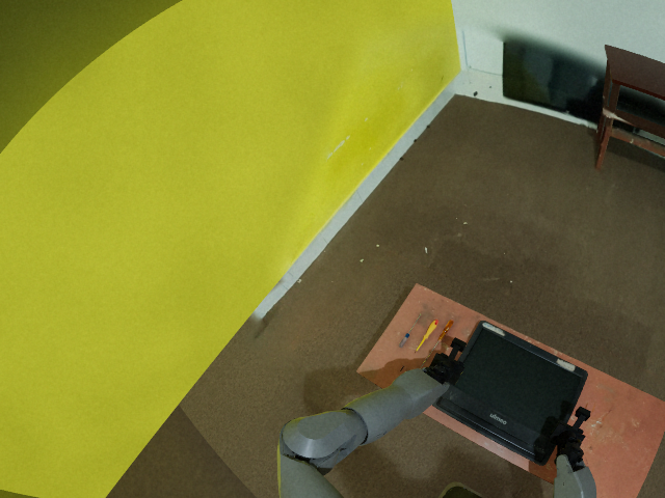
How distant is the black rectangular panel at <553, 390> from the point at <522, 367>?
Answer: approx. 14.3 centimeters
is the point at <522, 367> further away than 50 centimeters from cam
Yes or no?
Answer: yes
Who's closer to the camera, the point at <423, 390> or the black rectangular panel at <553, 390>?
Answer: the point at <423, 390>
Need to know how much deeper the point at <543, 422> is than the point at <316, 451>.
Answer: approx. 30.5 centimeters
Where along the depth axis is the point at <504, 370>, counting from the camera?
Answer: approx. 95.5 centimeters
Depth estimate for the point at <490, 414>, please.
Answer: approx. 88.6 centimeters
